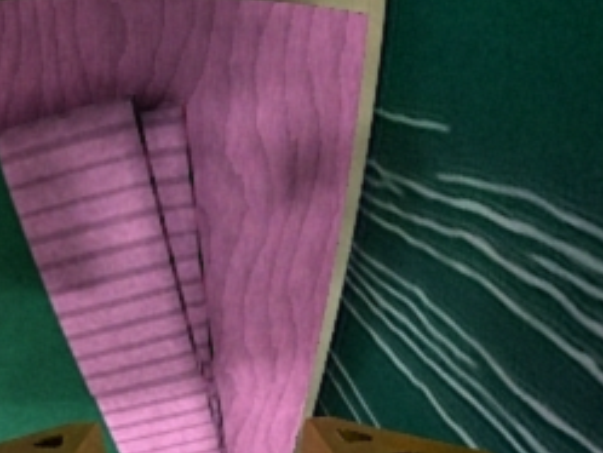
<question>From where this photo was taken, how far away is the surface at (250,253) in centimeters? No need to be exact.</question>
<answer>The surface at (250,253) sits about 13 cm away.</answer>
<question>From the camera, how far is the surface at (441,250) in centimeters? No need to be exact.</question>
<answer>17 cm or so.</answer>
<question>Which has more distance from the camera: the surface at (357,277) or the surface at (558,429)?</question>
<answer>The farther one is the surface at (357,277).</answer>
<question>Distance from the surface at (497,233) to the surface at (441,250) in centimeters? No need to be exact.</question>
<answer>3 cm or so.</answer>
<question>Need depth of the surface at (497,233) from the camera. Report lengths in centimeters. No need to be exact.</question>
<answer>14 cm, roughly.</answer>
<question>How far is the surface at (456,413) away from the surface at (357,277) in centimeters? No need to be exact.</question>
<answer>Close to 9 cm.</answer>
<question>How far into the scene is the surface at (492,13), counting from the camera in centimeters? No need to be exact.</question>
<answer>14 cm from the camera.</answer>
